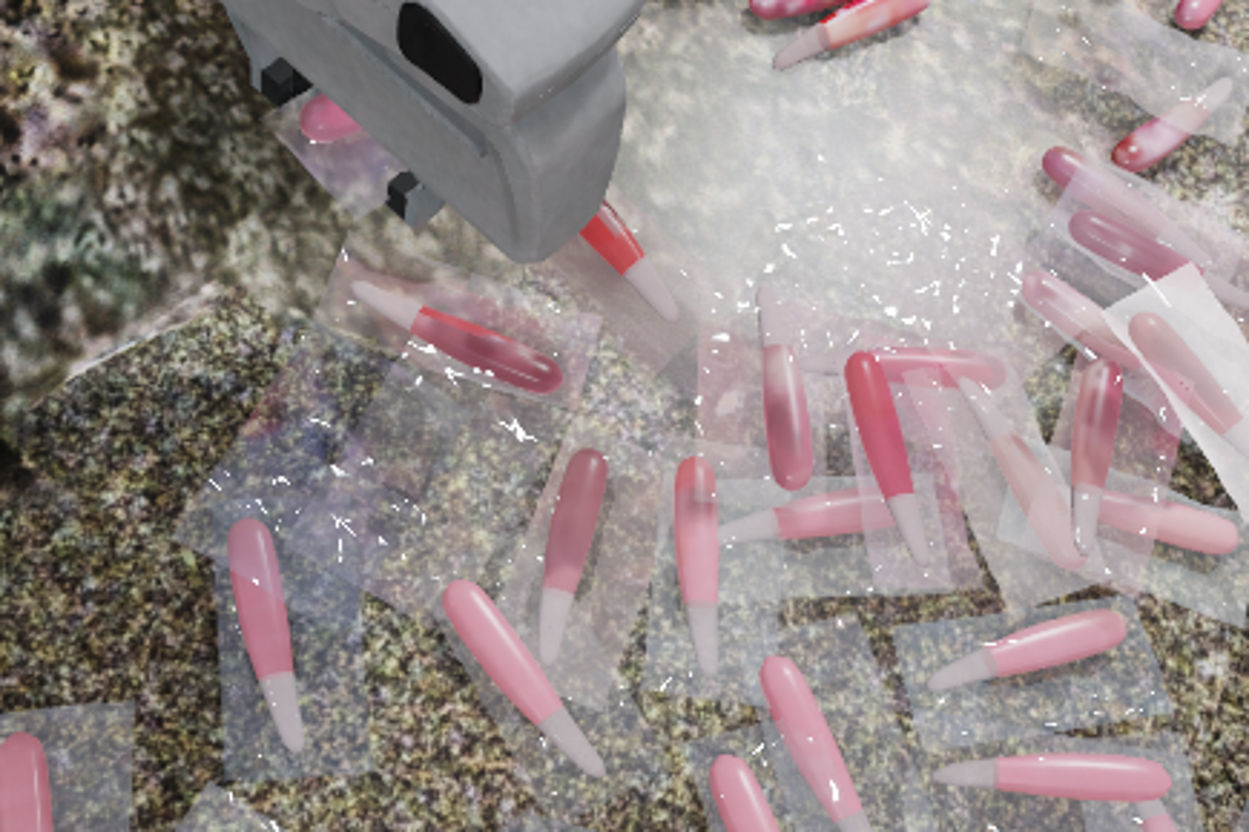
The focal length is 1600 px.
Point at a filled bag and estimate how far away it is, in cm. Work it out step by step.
Pixel: (391, 291)
Edge pixels: (330, 278), (588, 368)
Size in the image = √((588 − 330)² + (368 − 278)²) = 273 px
Actual size ≈ 11.7 cm
Depth = focal length × actual size / size in the image = 1600 × 11.7 / 273 = 68.6 cm
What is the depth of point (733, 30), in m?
0.789
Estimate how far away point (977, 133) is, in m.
0.795
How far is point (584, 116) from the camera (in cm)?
49.2
